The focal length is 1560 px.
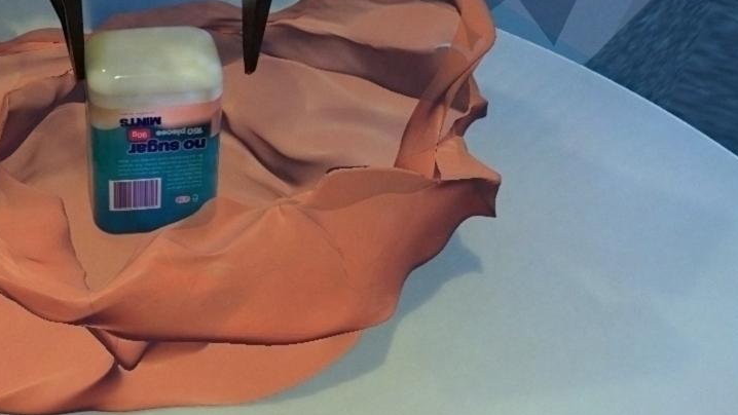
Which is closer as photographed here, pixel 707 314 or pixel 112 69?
pixel 112 69

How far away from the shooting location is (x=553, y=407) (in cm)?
68.7

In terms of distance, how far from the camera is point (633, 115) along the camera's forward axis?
840 mm

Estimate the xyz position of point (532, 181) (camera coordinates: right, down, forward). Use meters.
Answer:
(0.083, -0.013, 0.793)

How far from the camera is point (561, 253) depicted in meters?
0.757

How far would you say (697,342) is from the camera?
2.376 ft

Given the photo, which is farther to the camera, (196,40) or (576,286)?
(576,286)

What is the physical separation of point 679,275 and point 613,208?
52 millimetres

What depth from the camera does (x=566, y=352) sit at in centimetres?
71.1

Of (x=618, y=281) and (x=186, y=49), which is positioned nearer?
(x=186, y=49)

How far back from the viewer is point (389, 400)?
0.679 meters

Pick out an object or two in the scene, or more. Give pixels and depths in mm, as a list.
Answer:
- container (174, 122): 684 mm

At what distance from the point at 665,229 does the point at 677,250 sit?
0.57 inches

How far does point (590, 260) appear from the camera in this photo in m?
0.756

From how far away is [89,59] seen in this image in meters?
0.673

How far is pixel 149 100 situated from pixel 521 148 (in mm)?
223

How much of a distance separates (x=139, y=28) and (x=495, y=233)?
7.96 inches

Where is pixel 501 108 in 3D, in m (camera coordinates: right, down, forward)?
(0.070, -0.053, 0.832)
